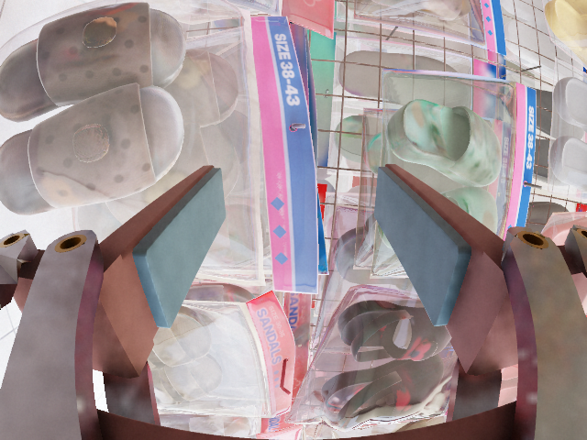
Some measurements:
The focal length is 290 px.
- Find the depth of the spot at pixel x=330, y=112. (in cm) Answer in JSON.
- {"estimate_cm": 42.3}
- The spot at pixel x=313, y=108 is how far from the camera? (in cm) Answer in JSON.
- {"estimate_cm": 33.0}
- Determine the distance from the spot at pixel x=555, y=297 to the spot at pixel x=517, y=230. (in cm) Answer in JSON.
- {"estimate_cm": 1.9}
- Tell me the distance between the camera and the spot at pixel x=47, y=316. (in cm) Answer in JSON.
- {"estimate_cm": 2.2}
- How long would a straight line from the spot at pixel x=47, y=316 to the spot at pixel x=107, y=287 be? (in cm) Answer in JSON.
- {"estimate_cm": 1.7}
